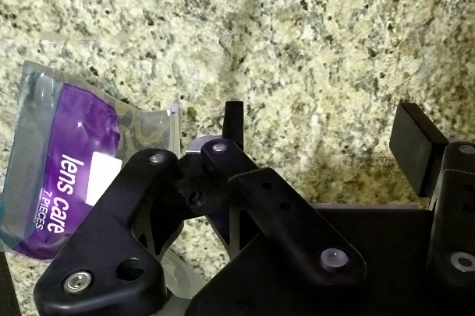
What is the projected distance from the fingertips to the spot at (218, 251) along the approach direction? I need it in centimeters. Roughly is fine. 17 cm
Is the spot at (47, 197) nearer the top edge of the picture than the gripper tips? no
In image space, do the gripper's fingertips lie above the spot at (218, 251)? yes
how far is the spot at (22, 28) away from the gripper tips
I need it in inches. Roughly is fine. 12 in
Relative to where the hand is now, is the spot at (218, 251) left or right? left
